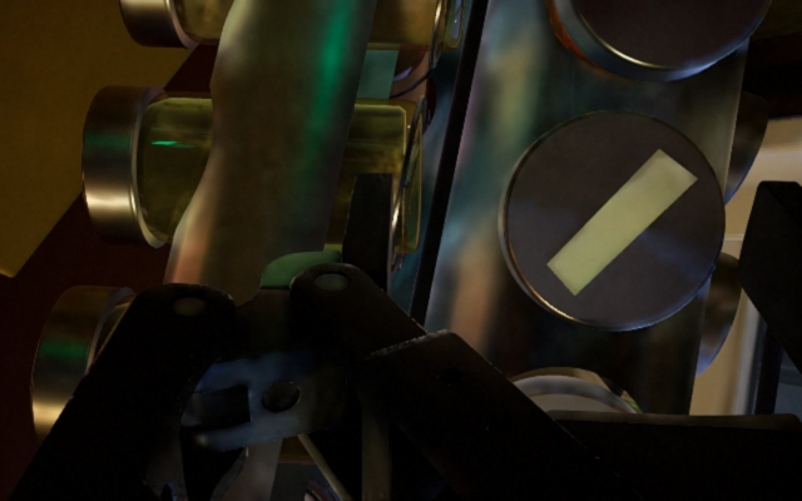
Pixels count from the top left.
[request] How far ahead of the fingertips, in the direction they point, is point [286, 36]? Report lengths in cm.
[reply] Around 5.0 cm to go.
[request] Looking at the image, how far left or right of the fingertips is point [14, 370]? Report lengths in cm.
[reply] 20.6 cm to the left, approximately.
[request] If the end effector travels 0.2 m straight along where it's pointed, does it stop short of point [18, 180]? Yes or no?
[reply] no
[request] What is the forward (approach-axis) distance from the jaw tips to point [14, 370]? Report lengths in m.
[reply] Approx. 0.161 m.
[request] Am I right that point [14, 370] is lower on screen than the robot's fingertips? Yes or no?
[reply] Yes.
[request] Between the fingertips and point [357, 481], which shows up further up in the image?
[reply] In the image, the fingertips appear further up.
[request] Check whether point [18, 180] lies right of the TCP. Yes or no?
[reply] no
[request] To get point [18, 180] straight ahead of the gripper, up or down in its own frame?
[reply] Move the gripper down.
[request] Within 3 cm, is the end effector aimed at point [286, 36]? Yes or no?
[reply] no
